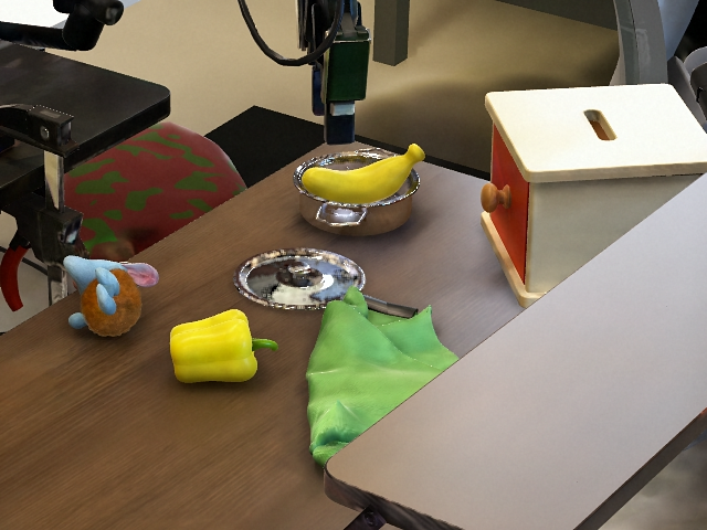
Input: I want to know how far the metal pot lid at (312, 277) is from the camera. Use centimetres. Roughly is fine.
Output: 192
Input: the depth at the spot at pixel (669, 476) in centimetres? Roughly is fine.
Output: 300
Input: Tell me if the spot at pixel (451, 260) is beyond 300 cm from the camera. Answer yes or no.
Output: No.
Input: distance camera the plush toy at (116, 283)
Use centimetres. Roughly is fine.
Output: 182
